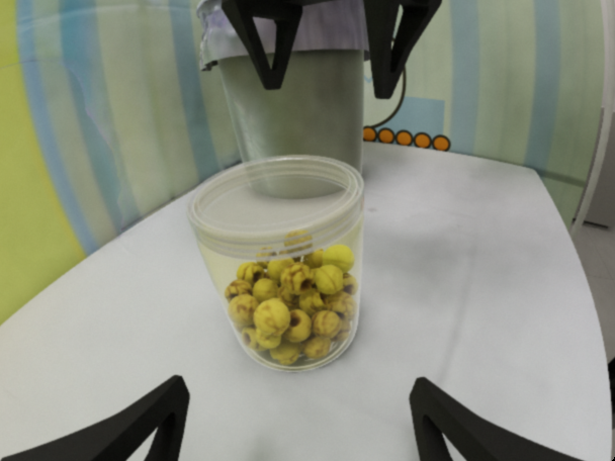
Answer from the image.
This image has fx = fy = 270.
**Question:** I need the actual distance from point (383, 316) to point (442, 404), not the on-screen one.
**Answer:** 145 mm

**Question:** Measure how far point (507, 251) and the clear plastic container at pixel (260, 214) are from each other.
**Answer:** 280 mm

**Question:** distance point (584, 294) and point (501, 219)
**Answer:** 154 mm

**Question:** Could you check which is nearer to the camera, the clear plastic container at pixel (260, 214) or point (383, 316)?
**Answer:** the clear plastic container at pixel (260, 214)

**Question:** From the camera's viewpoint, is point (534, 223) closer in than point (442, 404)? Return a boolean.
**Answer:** false

